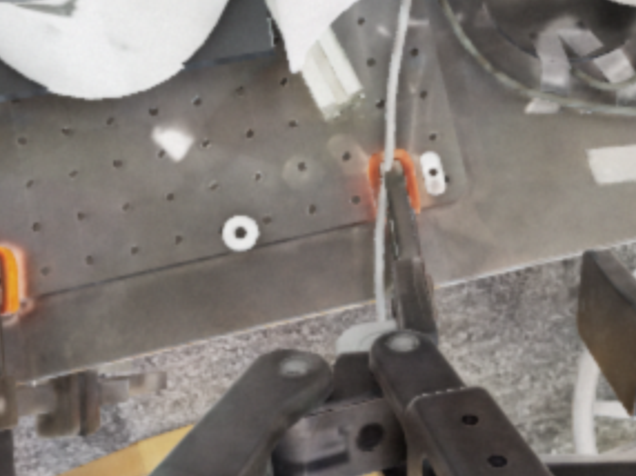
Q1. camera to the surface at (290, 341) distance pls
I need it in centimetres. Just the number.
A1. 116.4

Q2. Which is nearer to the camera, would you say: the surface at (348, 203) or the surface at (199, 359)?
A2. surface at (348, 203)

Q3. I need the actual distance from the surface at (290, 341) to the surface at (336, 203), not the on-screen one. I need it in centimetres. Just the number.
A3. 77.4

Q4. Range to the surface at (452, 408) (centimetres)? Just the number.
A4. 9.9

Q5. Tell me the distance between the camera and the surface at (336, 203). I need it in centimetres. Just the number.
A5. 41.3

Q6. Could you check if the surface at (439, 270) is closer to the camera than 60 cm?
A6. yes

Q7. Camera distance of the surface at (361, 236) (centimetres)? Just the number.
A7. 42.2

